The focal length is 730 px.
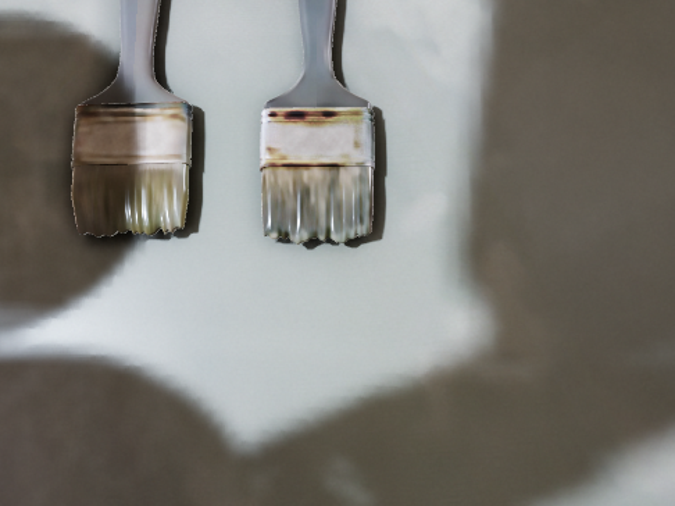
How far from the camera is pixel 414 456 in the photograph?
359 millimetres

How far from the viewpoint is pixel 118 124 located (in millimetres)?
393

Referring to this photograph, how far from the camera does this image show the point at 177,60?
16.45 inches

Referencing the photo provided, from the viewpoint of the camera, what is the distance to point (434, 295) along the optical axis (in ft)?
1.250

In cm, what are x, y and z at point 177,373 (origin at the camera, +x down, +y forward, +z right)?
(6.1, 37.0, -8.2)

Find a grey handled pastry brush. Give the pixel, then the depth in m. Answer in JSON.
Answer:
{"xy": [131, 138], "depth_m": 0.390}

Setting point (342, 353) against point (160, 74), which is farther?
point (160, 74)

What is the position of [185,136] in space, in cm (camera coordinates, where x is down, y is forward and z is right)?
(-6.3, 39.2, -8.2)

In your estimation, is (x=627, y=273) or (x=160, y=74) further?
(x=160, y=74)

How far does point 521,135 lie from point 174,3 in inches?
8.53

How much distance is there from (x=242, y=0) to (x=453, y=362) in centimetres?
24.2

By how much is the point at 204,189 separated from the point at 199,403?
0.115 meters

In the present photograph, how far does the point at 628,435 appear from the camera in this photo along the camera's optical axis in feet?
1.187

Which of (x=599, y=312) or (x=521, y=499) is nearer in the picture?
(x=521, y=499)

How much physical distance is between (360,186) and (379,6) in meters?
0.120

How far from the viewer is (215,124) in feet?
1.336

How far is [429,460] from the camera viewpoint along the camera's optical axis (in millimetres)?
359

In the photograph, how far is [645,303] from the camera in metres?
0.380
